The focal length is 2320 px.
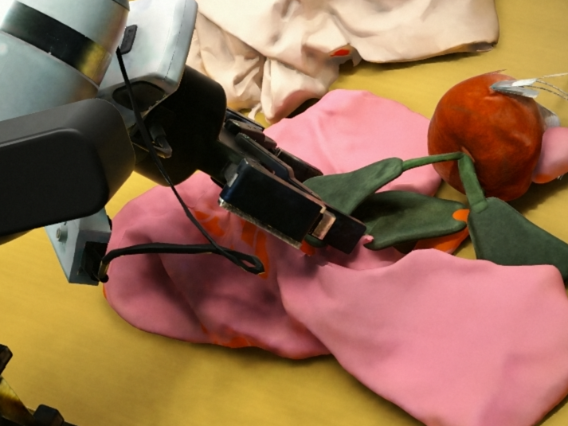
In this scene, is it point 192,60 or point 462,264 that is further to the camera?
point 192,60

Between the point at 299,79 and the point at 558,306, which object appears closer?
the point at 558,306

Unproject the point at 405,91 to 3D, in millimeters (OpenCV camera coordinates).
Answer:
(84, -84, 1606)

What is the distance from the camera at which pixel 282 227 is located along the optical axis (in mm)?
1421

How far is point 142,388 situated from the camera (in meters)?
1.509

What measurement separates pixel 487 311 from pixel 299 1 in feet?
0.990

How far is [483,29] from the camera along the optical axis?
1603 millimetres

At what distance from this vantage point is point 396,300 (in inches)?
56.29

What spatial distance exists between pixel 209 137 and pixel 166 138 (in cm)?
4.2

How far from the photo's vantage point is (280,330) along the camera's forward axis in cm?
147.4

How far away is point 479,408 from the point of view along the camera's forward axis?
1383mm

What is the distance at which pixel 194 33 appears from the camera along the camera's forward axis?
1696mm

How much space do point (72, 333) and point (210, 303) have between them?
11.8 cm

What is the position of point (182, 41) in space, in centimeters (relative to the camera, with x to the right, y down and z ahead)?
(-6.0, -10.1, 136.6)

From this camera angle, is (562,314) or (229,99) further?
(229,99)

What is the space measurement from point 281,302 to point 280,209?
0.286 ft

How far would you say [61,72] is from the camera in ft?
4.192
